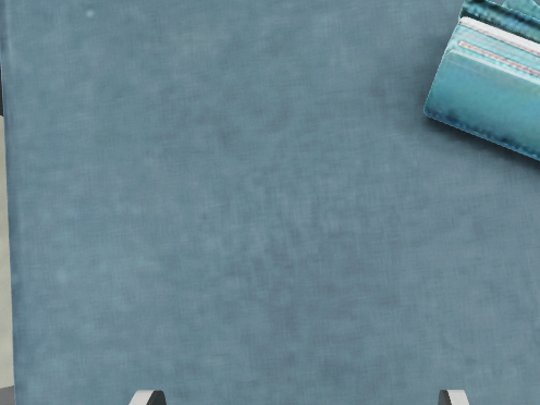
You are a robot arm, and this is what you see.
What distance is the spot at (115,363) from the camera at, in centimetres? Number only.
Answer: 35.4
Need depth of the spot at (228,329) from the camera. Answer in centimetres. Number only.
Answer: 34.2
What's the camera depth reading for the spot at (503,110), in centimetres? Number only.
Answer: 29.6
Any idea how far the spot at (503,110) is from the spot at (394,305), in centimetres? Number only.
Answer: 14.0
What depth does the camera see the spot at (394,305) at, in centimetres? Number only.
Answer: 32.2
